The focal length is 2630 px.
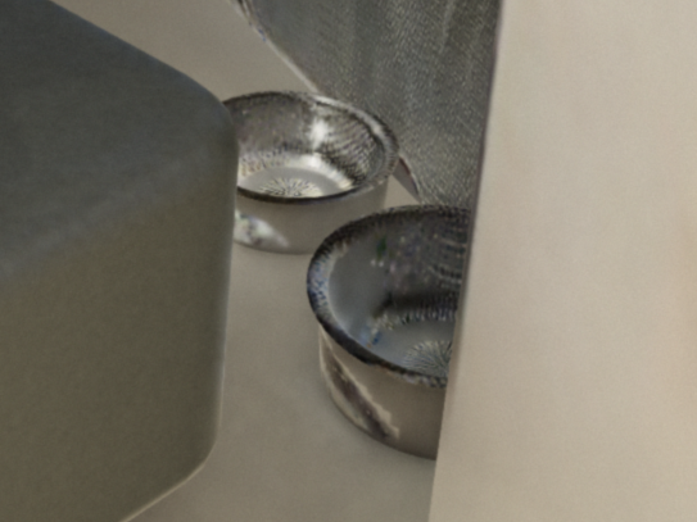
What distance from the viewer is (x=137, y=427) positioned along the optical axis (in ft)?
4.184

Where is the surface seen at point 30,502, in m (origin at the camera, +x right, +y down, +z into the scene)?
(-0.149, 0.113, 1.231)

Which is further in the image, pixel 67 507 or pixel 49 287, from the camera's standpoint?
pixel 67 507

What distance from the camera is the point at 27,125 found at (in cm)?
123.2

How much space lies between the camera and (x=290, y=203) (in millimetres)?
1577

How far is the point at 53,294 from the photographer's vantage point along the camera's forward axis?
1171 mm

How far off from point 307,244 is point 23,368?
0.447m

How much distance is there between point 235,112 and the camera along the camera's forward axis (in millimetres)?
1660

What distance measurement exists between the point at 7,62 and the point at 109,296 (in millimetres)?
144

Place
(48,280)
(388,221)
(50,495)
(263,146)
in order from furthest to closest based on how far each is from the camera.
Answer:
(263,146) > (388,221) > (50,495) > (48,280)

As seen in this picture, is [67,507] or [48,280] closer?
[48,280]

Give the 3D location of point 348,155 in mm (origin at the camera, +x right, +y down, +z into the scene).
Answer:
(0, -67, 1673)

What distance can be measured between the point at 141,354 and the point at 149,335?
0.034ft

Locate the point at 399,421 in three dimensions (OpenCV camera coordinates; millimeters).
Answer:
(28, 89, 1452)

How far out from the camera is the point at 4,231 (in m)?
1.162

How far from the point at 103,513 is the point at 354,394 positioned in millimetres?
223

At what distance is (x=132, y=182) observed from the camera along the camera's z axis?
1.204m

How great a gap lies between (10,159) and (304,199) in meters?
0.395

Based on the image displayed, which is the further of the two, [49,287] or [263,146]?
[263,146]

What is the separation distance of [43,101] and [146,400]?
0.501 ft

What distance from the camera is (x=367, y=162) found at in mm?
1658

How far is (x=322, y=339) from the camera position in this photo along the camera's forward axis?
58.43 inches

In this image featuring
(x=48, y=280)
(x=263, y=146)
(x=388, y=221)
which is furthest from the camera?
(x=263, y=146)
